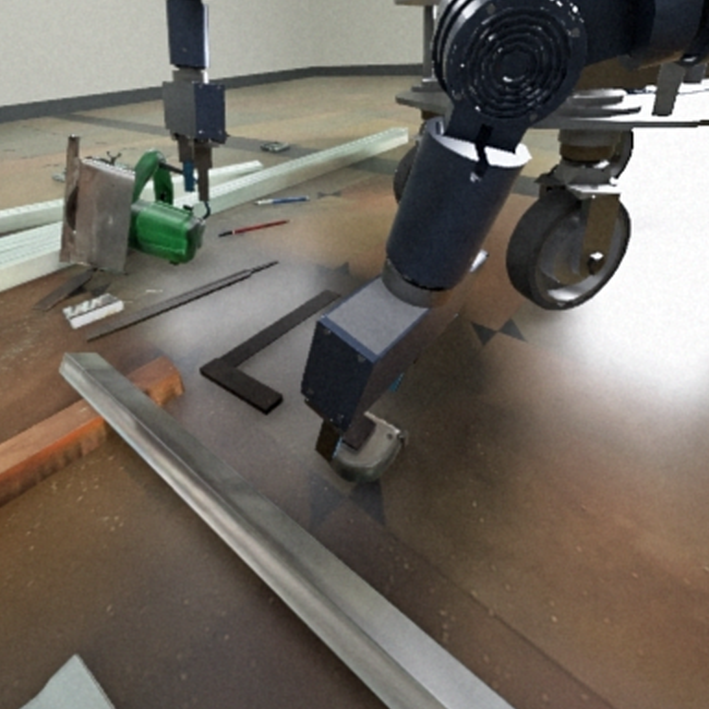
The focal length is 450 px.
- How far back from the lens is point [45, 698]?
- Around 29.3 centimetres.
- Distance from camera to the green circular saw located at [104, 220] minus distance to point [102, 423]: what is it?
- Roughly 26.2 centimetres.
- between point [702, 96] and point [340, 423] which is further from camera
- The farther one is point [702, 96].
